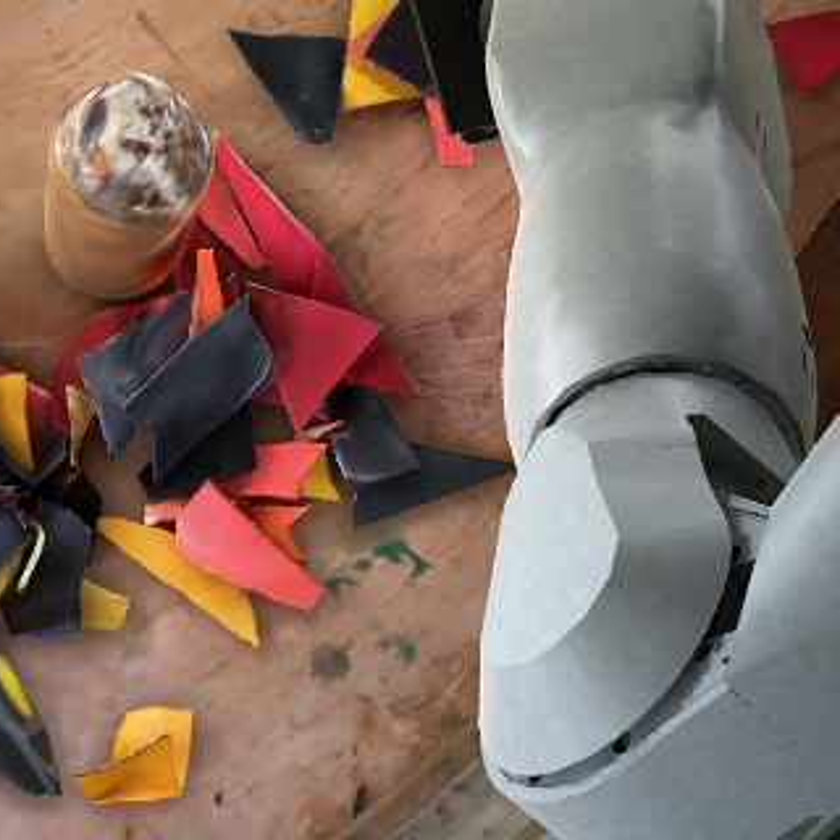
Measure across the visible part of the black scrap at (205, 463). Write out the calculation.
Physical size ≈ 5.4 cm
Opposite edges: (151, 498), (254, 432)
Apparent size = √((254 - 151)² + (498 - 432)²) = 122 px
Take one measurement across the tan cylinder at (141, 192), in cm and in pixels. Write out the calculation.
Physical size ≈ 6.6 cm
Opposite edges: (47, 157), (194, 212)
Apparent size = √((194 - 47)² + (212 - 157)²) = 157 px
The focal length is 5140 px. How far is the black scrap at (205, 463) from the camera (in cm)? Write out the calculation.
Depth = focal length · physical size / apparent size = 5140 · 5.4 / 122 = 227.5 cm
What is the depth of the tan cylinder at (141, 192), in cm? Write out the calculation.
Depth = focal length · physical size / apparent size = 5140 · 6.6 / 157 = 216.1 cm
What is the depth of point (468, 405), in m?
2.23
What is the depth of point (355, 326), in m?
2.22
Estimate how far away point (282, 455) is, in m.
2.20
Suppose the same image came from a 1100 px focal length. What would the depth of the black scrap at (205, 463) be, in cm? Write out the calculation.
Depth = focal length · physical size / apparent size = 1100 · 5.4 / 122 = 48.7 cm
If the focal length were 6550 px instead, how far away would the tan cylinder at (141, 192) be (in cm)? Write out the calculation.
Depth = focal length · physical size / apparent size = 6550 · 6.6 / 157 = 275.4 cm
